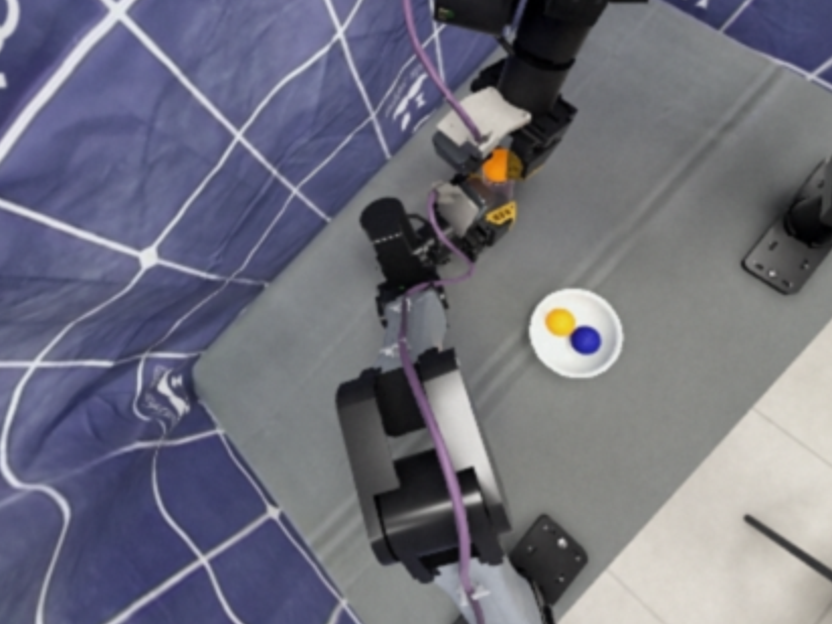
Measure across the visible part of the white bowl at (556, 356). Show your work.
Physical size ≈ 11.4 cm
Edges: (575, 289), (575, 377)
Size in pixels = 377 - 289 = 88 px
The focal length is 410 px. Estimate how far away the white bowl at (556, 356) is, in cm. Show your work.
Depth = focal length · physical size / size in pixels = 410 · 11.4 / 88 = 53.1 cm
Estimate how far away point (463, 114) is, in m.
0.319
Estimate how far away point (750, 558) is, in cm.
106.7
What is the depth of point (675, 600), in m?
1.076
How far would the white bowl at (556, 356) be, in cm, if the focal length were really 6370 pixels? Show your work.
Depth = focal length · physical size / size in pixels = 6370 · 11.4 / 88 = 825.2 cm
